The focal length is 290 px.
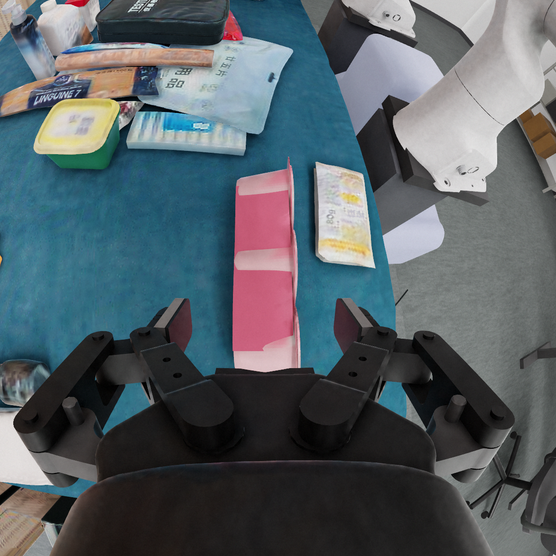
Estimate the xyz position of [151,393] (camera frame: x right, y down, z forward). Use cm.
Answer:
(-4.2, 3.9, 8.5)

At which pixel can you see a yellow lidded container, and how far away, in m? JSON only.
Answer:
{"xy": [79, 145], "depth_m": 0.214}

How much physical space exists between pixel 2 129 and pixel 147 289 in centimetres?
34.6

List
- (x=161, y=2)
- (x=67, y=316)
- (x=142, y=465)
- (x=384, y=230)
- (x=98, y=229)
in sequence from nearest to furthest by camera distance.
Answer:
(x=142, y=465), (x=67, y=316), (x=98, y=229), (x=161, y=2), (x=384, y=230)

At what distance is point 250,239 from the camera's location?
250 mm

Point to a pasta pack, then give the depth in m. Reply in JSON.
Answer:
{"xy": [68, 83], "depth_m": 0.257}

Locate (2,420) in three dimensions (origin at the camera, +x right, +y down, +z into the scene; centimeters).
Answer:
(-26.9, 14.4, 16.6)

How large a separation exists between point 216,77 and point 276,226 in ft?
0.820

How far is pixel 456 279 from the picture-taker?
1.386m

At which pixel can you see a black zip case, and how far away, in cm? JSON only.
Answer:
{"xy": [191, 12], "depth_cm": 29.0}

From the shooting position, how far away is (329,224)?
306mm

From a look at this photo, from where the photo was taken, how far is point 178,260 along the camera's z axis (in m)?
0.278

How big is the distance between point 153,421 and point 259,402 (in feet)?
0.092

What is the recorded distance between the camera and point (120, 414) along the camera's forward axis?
22.9cm

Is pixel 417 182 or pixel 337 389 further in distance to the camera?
pixel 417 182

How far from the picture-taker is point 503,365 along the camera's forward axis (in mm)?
1393

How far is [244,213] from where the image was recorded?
25.6 cm

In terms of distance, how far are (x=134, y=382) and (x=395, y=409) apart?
1.025 feet

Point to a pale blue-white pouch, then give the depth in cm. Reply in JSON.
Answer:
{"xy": [199, 92], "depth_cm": 30.9}

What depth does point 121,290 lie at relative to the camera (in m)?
0.255

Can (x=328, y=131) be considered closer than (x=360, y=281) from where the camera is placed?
No
